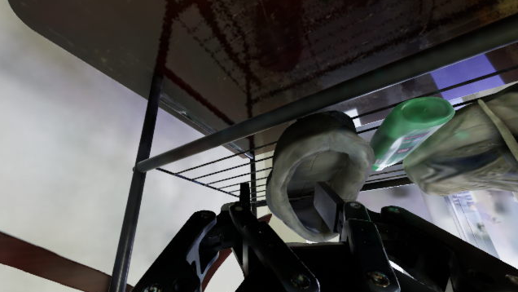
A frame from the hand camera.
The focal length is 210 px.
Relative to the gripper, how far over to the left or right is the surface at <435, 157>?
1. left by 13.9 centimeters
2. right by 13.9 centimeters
2
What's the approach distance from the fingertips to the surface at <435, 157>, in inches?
0.8 inches
